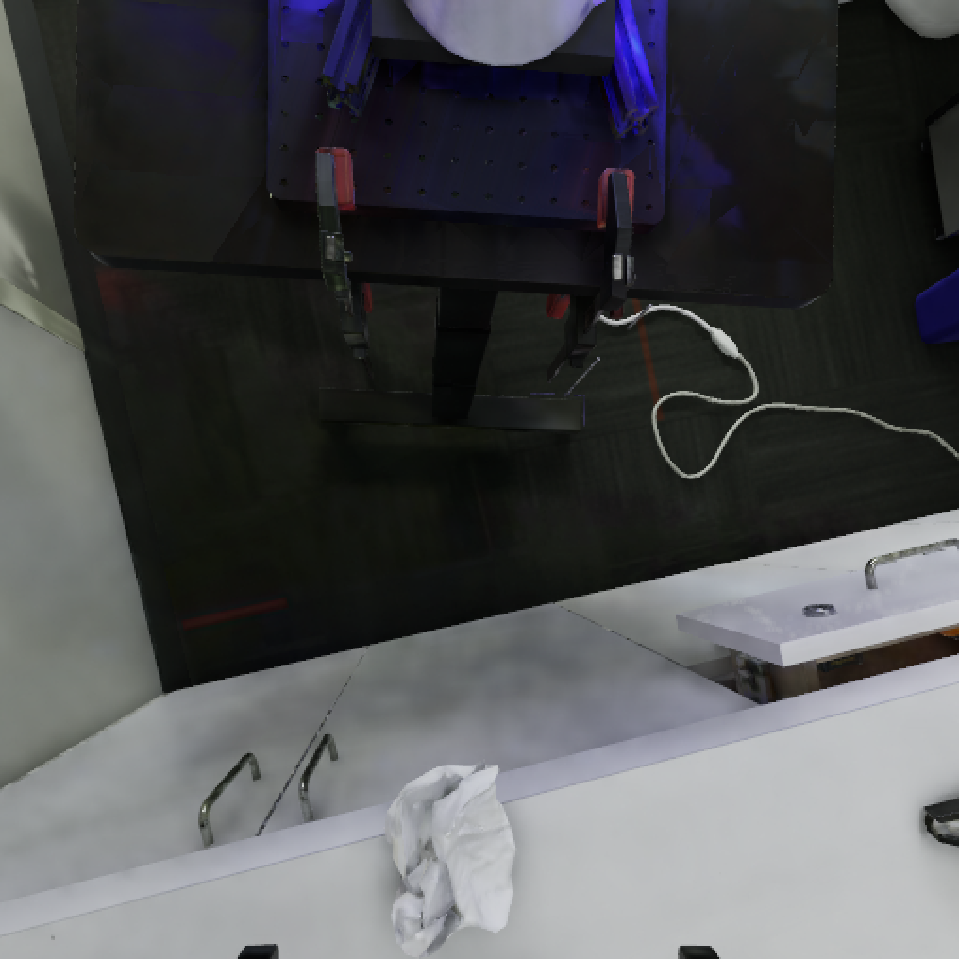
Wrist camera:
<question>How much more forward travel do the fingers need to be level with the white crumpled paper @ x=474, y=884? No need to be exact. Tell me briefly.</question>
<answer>About 15 cm along the axis.</answer>
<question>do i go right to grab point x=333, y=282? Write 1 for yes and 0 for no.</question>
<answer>0</answer>
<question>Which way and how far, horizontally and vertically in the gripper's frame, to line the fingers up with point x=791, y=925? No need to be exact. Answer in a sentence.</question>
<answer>Move the gripper 21 cm right and 15 cm down.</answer>
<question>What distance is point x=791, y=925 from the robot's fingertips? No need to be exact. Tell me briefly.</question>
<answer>About 33 cm.</answer>
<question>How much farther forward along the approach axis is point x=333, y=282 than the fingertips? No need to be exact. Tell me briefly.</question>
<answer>About 20 cm along the axis.</answer>
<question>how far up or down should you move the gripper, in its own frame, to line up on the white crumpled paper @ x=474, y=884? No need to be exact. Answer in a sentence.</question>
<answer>Move the gripper 9 cm down.</answer>
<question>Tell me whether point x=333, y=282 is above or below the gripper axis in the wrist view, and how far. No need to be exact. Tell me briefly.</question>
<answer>About 28 cm up.</answer>
